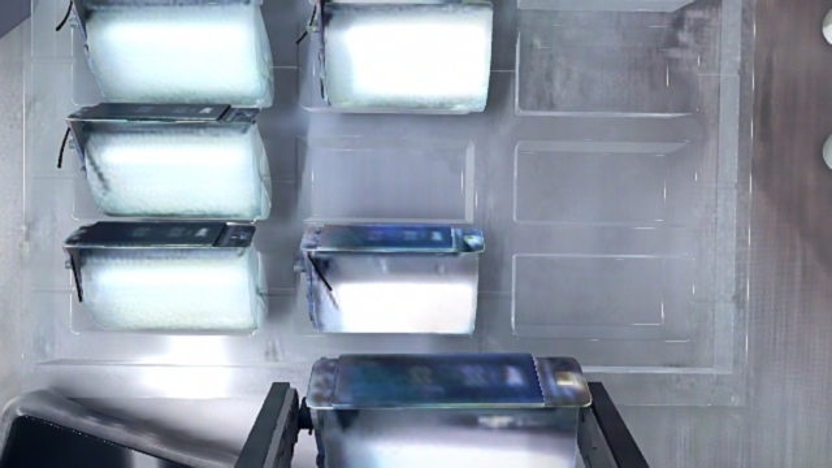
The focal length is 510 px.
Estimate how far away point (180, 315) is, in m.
0.209
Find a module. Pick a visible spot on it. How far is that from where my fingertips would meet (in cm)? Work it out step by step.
Where the fingertips would meet: at (436, 406), depth ≈ 13.9 cm
Module: at (159, 157), depth ≈ 20.3 cm
Forward = object depth - fingertip depth = 20.3 - 13.9 = 6.4 cm
Right of the fingertips ≈ -10.9 cm
Down from the fingertips ≈ -7.8 cm
Straight-line distance = √(forward² + right² + down²) = √(6.4² + (-10.9)² + (-7.8)²) = 14.9 cm
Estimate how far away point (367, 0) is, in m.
0.200
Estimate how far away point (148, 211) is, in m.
0.214
